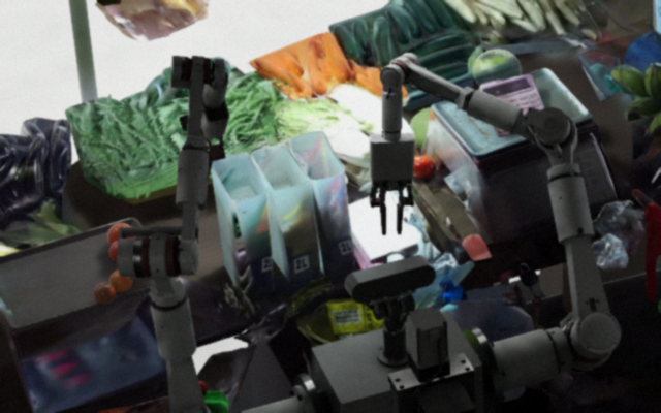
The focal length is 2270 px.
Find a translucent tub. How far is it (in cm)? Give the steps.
Position in the image: (341, 257)
Opposite edges: (309, 132), (346, 272)
Size in pixels = √((346 - 309)² + (272 - 132)²) = 145 px
True size ≈ 29.3 cm
Depth = focal length × true size / size in pixels = 2270 × 29.3 / 145 = 458.7 cm
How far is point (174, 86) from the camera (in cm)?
395.6
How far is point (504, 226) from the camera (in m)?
4.466
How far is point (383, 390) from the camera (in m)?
3.992
